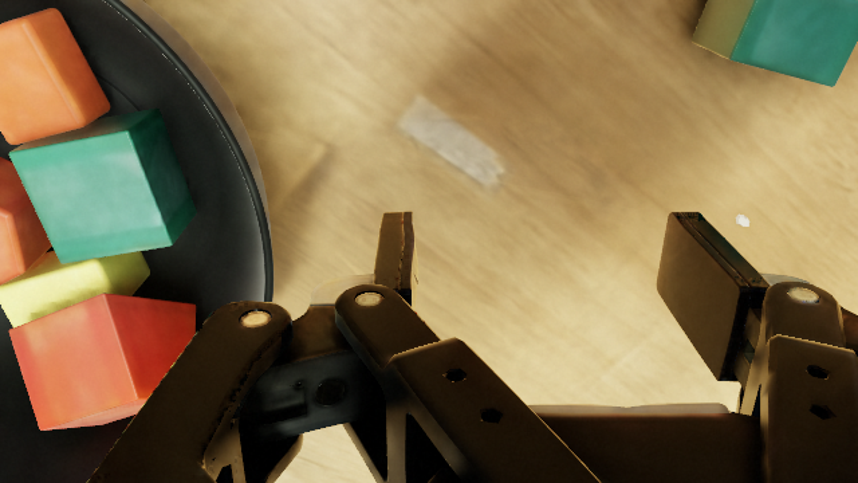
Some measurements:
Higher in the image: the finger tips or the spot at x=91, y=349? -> the finger tips
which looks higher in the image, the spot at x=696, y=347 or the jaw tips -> the jaw tips
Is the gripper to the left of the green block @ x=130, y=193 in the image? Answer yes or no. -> no
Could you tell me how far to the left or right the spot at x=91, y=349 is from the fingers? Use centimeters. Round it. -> left: 13
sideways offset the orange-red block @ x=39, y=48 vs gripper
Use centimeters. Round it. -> left: 13
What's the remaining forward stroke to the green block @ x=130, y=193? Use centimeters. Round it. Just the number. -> 5
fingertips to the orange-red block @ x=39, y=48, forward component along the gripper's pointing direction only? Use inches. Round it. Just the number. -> 2
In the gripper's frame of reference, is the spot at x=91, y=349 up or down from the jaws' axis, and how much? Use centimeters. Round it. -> down: 4
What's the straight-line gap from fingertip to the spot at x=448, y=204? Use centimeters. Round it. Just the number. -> 8
